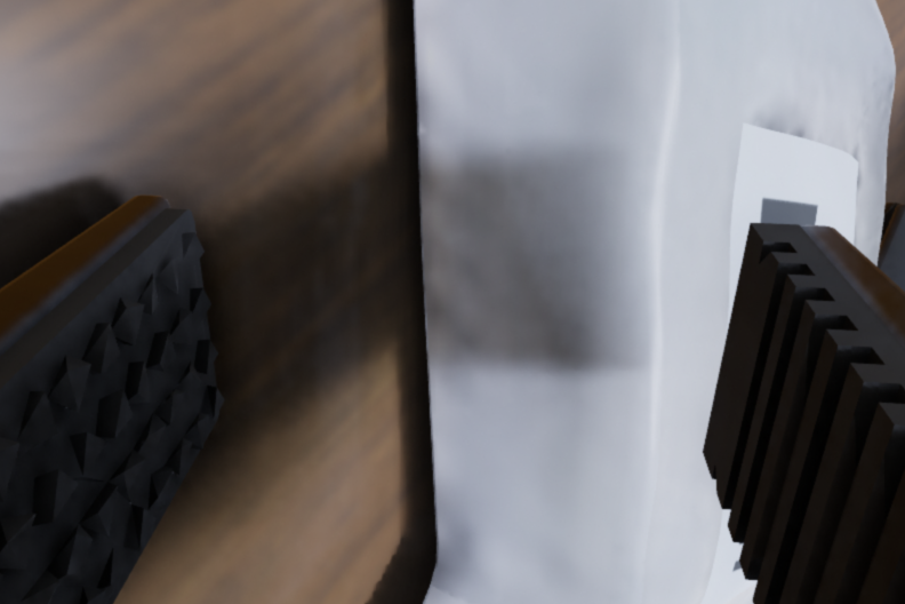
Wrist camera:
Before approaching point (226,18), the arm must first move 1.1 in left and 0.9 in up.
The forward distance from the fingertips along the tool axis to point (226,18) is 0.9 in.
